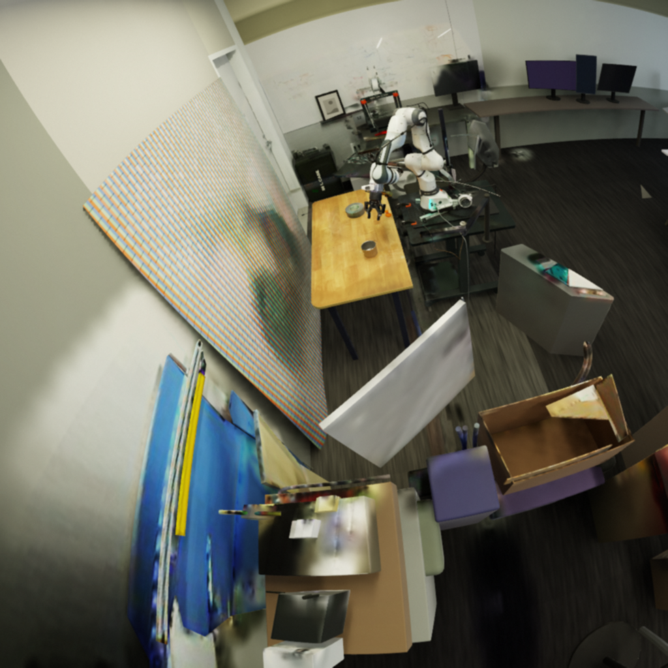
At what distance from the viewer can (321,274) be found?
2.13 meters

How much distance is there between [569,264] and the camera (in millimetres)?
2441

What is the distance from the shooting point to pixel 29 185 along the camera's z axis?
1.897 feet

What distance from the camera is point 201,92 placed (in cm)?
161.4

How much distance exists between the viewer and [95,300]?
808 mm

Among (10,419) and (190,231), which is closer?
(10,419)

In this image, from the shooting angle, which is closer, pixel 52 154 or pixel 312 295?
pixel 52 154

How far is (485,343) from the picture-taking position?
90.97 inches

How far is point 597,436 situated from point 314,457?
173.8cm

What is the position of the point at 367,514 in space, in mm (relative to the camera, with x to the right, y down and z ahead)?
(107, 575, 983)

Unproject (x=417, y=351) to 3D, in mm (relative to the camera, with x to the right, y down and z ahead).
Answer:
(235, 50, 939)

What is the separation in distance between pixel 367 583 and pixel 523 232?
3098 mm

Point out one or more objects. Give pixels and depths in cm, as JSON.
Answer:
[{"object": "filament printer", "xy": [368, 115], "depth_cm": 310.1}]

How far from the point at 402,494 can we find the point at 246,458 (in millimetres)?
682

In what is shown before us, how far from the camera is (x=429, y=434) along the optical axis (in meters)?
2.07

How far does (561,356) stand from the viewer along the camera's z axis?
204.6cm

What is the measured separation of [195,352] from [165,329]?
148 millimetres

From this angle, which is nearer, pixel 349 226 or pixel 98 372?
pixel 98 372
